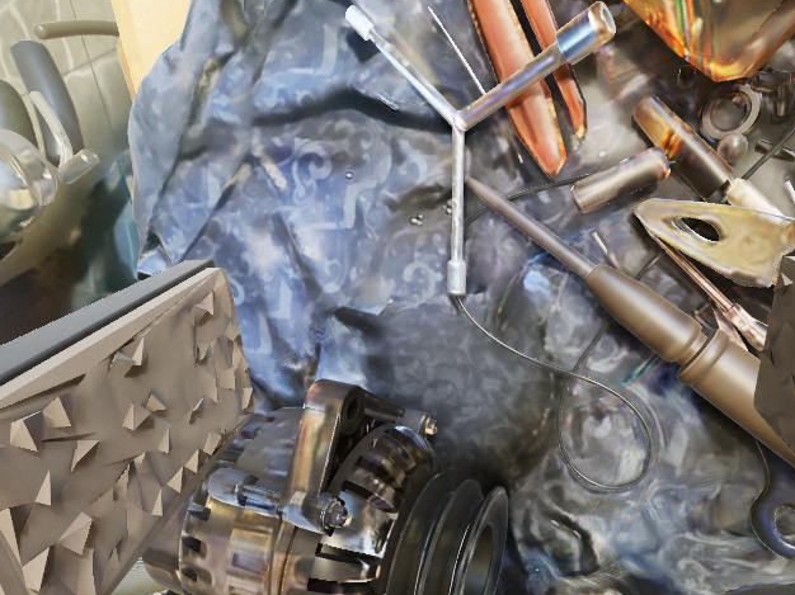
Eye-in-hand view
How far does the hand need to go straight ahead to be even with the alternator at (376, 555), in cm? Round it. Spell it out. Eleven centimetres
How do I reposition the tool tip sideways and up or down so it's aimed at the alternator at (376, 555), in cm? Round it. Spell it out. Left: five centimetres, down: sixteen centimetres
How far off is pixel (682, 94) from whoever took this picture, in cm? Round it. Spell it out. Twenty-six centimetres
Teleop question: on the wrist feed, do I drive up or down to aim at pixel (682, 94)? Up
